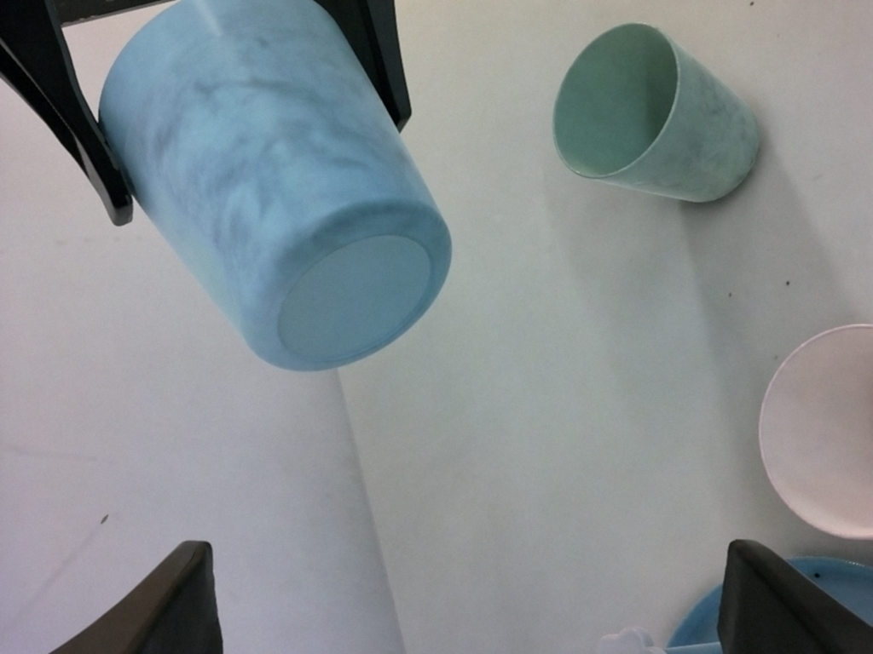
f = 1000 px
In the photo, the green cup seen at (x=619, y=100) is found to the right of the gripper.
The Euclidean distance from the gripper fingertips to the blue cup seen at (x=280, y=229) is 9.1 cm.
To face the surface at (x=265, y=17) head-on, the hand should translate 4.9 cm to the left and 9.4 cm up.
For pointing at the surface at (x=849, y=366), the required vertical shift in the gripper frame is down.
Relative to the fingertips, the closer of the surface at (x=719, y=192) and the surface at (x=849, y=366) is the surface at (x=849, y=366).
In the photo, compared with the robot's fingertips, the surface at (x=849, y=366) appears higher.
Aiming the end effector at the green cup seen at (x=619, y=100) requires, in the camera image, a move up.
